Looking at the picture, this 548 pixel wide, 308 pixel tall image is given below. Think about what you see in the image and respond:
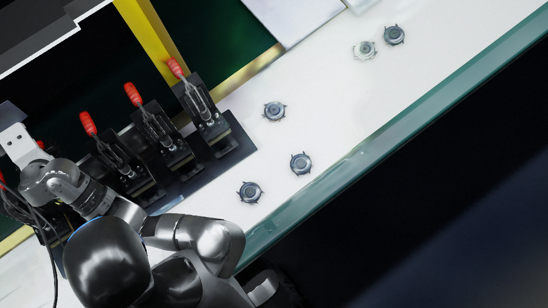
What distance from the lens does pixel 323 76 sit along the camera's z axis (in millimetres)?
1429

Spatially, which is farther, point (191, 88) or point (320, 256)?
point (320, 256)

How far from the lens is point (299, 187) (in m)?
1.340

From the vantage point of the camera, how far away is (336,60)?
1440mm

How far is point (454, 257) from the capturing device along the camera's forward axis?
197.2cm

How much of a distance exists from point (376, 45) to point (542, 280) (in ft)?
3.403

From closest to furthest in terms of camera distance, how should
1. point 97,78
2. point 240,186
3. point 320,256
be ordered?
point 240,186, point 97,78, point 320,256

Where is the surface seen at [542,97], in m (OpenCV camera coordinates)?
(0.974, -0.207, 2.127)

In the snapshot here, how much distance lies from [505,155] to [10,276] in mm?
1618

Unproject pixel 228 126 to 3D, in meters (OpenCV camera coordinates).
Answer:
(-0.100, -0.061, 1.299)

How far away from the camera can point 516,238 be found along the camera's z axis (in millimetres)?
1969

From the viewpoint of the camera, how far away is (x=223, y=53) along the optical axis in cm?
149.2

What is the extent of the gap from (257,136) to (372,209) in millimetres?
805

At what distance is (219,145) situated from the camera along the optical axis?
1.379 metres

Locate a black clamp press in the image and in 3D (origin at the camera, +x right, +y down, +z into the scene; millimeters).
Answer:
(175, 167), at (-219, 30, 1306)

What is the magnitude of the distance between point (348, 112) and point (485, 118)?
0.944m

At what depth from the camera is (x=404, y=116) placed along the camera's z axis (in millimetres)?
1368
